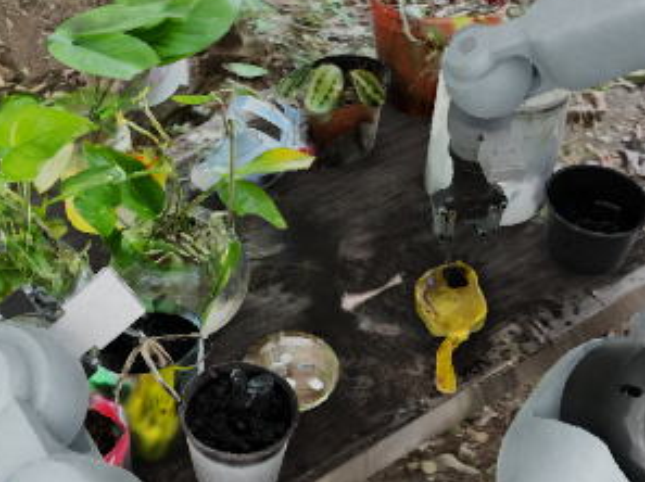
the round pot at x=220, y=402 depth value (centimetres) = 119
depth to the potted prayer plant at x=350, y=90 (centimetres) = 167
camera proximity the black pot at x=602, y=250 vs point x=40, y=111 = point x=40, y=111
